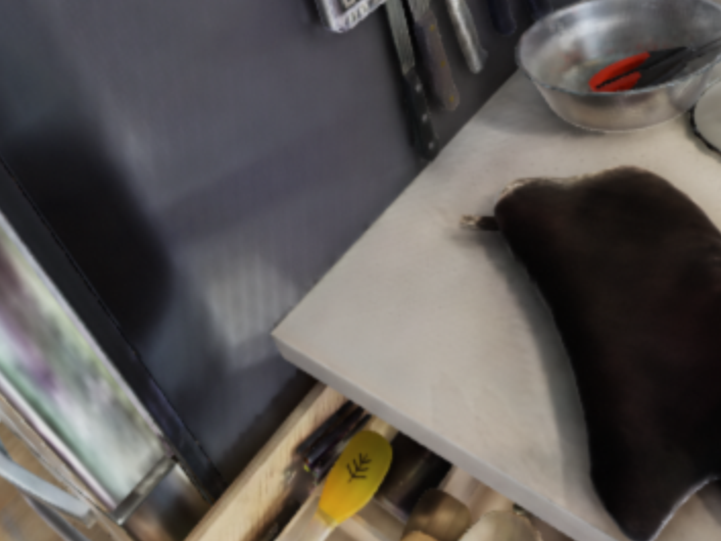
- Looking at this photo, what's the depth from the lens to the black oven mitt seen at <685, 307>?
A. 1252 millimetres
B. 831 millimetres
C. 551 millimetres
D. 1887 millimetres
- C
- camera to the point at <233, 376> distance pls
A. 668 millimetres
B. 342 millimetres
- A
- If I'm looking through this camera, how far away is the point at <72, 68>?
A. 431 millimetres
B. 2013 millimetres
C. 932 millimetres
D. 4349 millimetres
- A
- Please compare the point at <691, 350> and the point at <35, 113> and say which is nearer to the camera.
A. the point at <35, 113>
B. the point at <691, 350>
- A
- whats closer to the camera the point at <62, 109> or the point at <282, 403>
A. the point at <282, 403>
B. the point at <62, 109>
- B
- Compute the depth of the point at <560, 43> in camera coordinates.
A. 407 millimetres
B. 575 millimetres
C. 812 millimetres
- C
